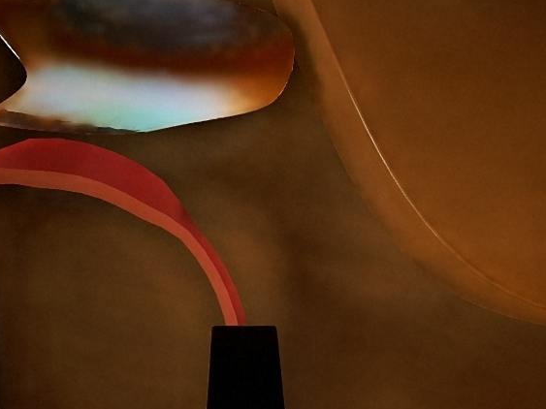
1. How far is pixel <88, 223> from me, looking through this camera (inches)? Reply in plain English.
In camera coordinates, pixel <88, 223> has a depth of 5.9 in.
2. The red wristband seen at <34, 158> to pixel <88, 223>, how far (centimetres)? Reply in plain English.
The 3D distance between the red wristband seen at <34, 158> and pixel <88, 223> comes to 4.0 cm.
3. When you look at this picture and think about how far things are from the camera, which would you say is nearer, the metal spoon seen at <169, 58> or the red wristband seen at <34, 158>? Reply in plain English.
In the comparison between the metal spoon seen at <169, 58> and the red wristband seen at <34, 158>, the closer to the camera is the red wristband.
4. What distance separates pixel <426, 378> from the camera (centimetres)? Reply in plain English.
In camera coordinates, pixel <426, 378> has a depth of 16.2 cm.
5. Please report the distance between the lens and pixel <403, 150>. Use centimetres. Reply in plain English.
In this image, the depth of pixel <403, 150> is roughly 15.2 cm.
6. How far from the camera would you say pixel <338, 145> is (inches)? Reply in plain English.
From the lens, pixel <338, 145> is about 6.6 in away.
